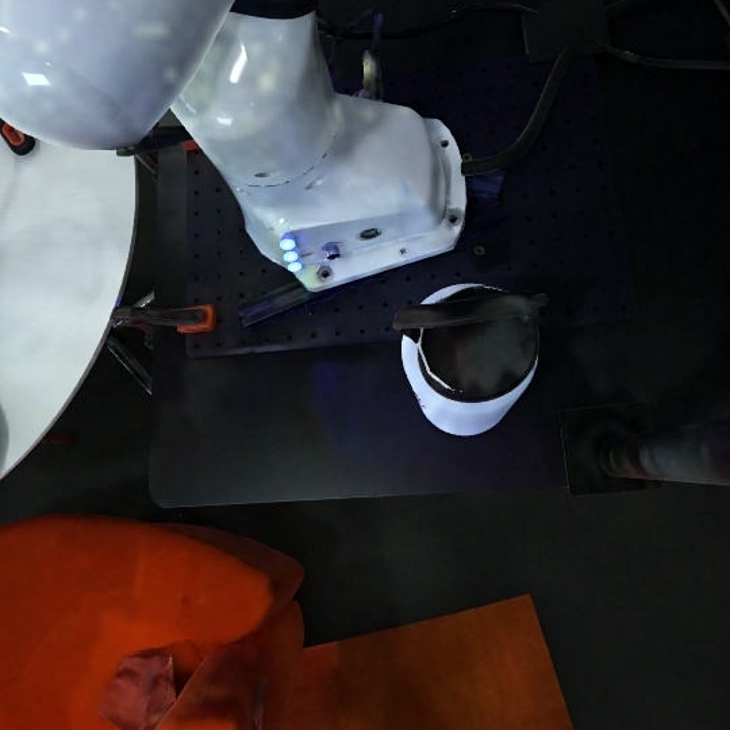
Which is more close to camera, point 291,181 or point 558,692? Should be point 291,181.
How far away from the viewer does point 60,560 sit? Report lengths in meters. Approximately 1.05m.
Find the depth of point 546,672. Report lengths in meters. Approximately 1.30m.
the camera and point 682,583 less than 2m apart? yes
